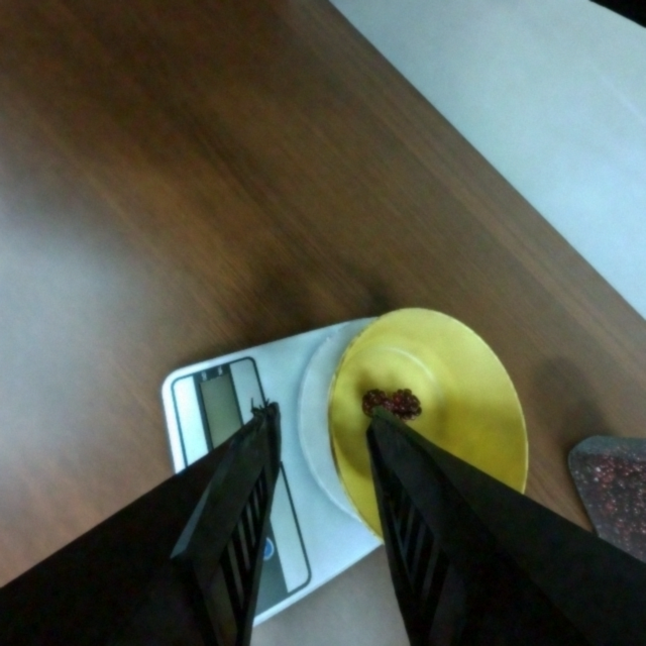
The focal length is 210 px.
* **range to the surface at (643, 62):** 9.3 inches.
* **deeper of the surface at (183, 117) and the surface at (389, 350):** The surface at (183, 117).
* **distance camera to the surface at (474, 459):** 5.1 inches.
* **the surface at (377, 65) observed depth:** 14.3 inches.
